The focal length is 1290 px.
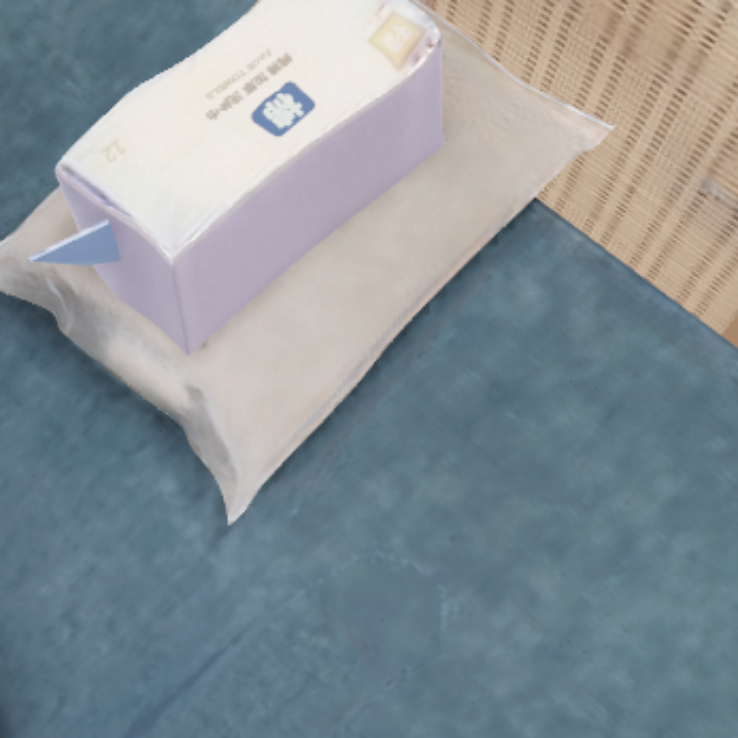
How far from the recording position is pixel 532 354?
2.613 feet

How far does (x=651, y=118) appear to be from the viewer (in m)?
1.261

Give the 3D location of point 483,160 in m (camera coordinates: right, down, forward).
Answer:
(0.071, -0.129, 0.795)

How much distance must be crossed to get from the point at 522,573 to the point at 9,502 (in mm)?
298

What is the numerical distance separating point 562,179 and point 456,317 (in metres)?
0.704

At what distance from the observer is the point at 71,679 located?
726 millimetres

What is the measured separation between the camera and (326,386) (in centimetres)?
74.7

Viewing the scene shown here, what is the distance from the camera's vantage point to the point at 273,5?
2.348 feet

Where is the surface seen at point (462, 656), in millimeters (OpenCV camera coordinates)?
(50, 156, 740)

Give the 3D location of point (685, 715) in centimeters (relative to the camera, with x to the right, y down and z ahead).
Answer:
(16.8, 18.4, 73.6)

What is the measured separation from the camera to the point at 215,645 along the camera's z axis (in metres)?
0.736

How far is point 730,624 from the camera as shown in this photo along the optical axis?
752mm

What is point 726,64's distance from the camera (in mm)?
1132

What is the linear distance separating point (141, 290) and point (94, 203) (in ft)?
0.217

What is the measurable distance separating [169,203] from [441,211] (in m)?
0.195

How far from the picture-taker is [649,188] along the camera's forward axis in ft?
4.452
